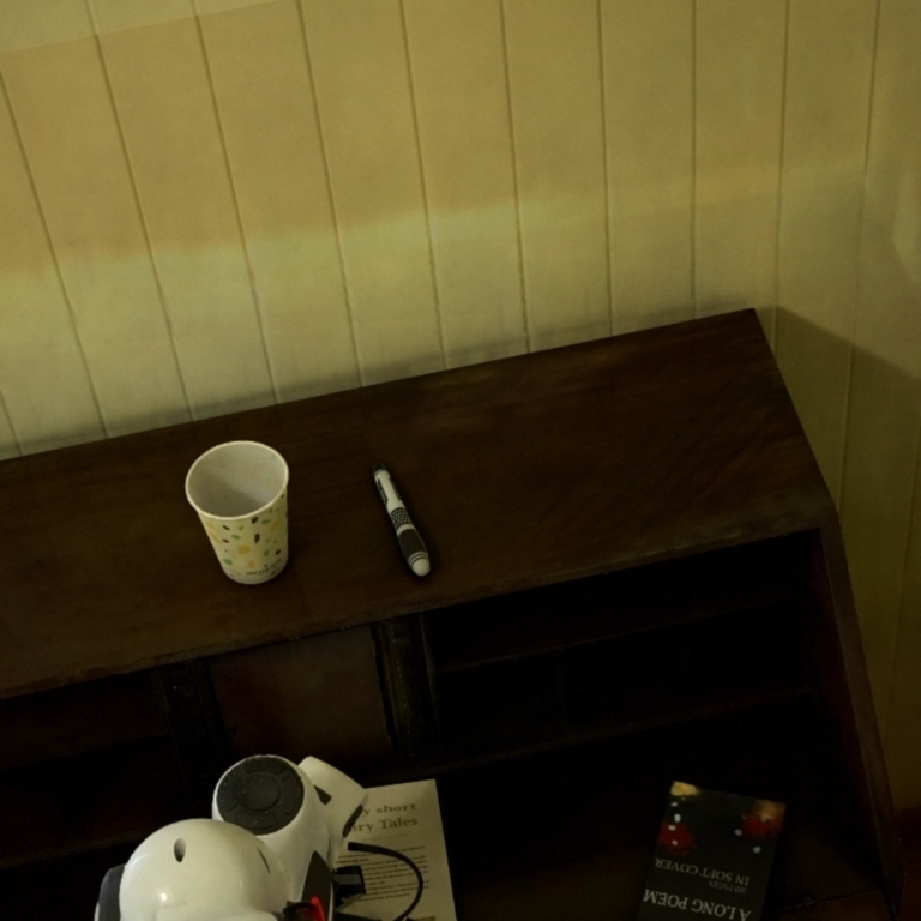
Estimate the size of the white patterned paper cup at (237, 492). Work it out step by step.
Real size ≈ 12.8 cm
Edge pixels: (237, 441), (237, 581)
Size in pixels = 581 − 441 = 140 px
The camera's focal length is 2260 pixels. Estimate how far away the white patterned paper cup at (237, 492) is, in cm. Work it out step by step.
Depth = focal length × real size ÷ size in pixels = 2260 × 12.8 ÷ 140 = 206.6 cm
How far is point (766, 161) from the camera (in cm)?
209.2
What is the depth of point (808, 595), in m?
2.118
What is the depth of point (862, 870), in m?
2.074
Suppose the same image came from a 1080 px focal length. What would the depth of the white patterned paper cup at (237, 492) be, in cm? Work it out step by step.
Depth = focal length × real size ÷ size in pixels = 1080 × 12.8 ÷ 140 = 98.7 cm
